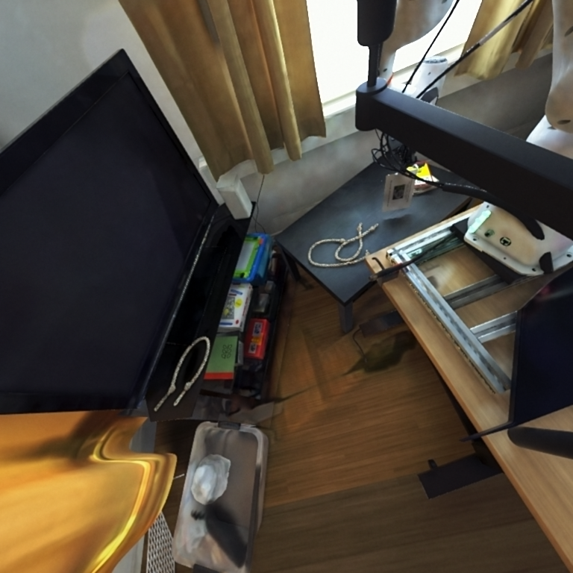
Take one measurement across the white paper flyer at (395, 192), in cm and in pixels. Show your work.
Real span ≈ 13.5 cm
Edges: (384, 191), (412, 195)
Apparent span = √((412 − 384)² + (195 − 191)²) = 28 px
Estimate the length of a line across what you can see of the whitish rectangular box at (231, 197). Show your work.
Real span ≈ 12.1 cm
Edges: (224, 201), (245, 191)
Apparent span = √((245 − 224)² + (201 − 191)²) = 23 px
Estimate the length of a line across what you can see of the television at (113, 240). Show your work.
Real span ≈ 108.4 cm
Edges: (113, 53), (113, 410)
Apparent span = 410 − 53 = 357 px
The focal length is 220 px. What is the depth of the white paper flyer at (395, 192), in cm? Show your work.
Distance = focal length × real span ÷ apparent span = 220 × 13.5 ÷ 28 = 106.1 cm
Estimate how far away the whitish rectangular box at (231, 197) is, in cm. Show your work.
Distance = focal length × real span ÷ apparent span = 220 × 12.1 ÷ 23 = 115.7 cm
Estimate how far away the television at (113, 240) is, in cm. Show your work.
Distance = focal length × real span ÷ apparent span = 220 × 108.4 ÷ 357 = 66.8 cm
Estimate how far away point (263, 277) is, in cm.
126.9
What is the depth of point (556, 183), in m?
0.119
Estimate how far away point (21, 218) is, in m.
0.482
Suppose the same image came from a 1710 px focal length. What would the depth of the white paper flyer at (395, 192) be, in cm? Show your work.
Distance = focal length × real span ÷ apparent span = 1710 × 13.5 ÷ 28 = 824.5 cm
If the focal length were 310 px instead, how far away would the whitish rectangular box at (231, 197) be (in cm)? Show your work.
Distance = focal length × real span ÷ apparent span = 310 × 12.1 ÷ 23 = 163.1 cm
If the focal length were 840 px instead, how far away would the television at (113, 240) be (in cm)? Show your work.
Distance = focal length × real span ÷ apparent span = 840 × 108.4 ÷ 357 = 255.1 cm
